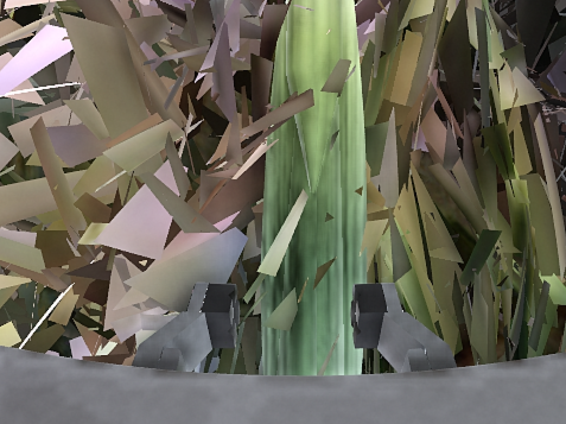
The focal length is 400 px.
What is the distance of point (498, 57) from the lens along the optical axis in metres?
0.14

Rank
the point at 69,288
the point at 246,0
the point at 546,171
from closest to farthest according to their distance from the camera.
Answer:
the point at 546,171
the point at 246,0
the point at 69,288

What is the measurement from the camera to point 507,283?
5.16 inches

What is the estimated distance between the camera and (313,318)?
161mm

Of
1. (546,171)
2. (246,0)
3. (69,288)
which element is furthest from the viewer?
(69,288)

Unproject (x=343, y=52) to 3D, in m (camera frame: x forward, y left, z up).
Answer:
(0.140, -0.022, 0.060)

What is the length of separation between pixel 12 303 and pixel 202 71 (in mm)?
155

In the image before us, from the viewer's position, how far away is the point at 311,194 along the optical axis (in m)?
0.15

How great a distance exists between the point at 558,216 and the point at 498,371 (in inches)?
2.82

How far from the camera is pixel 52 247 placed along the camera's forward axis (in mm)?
156

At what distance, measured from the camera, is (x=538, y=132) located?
0.407 feet

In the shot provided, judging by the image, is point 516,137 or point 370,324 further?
point 516,137

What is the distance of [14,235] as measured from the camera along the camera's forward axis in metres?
0.14

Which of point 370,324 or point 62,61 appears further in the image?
point 62,61

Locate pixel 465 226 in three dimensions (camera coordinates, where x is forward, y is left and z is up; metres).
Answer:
(0.246, -0.122, -0.009)

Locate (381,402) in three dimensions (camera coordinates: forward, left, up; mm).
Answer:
(82, -22, -44)

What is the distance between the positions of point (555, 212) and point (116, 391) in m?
0.15

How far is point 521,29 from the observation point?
0.13 metres

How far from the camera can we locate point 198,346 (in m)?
0.12

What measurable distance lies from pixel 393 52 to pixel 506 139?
7.3 centimetres

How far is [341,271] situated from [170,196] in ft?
0.23

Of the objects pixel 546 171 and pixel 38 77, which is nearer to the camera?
pixel 546 171

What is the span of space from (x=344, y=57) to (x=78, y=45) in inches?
3.65
